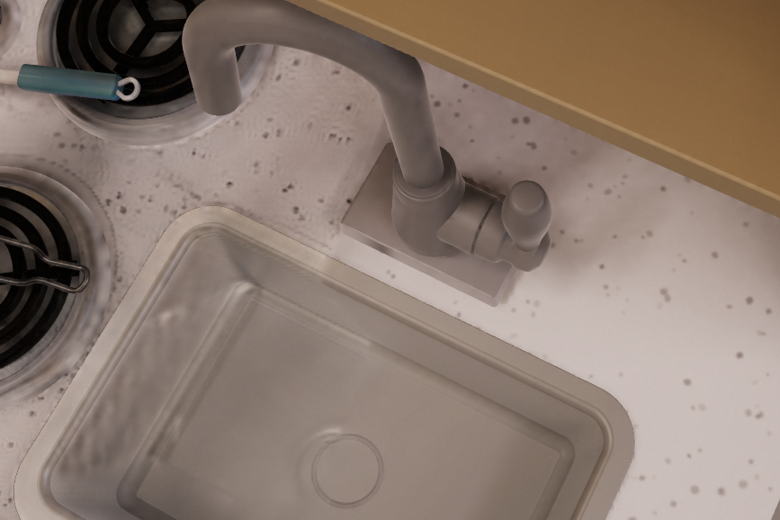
The width of the tap lever seen at (521, 219) is 1 inch.
Comparing how far the tap lever seen at (521, 219) and the kitchen utensil seen at (111, 90) are from the camera, the farther is the kitchen utensil.
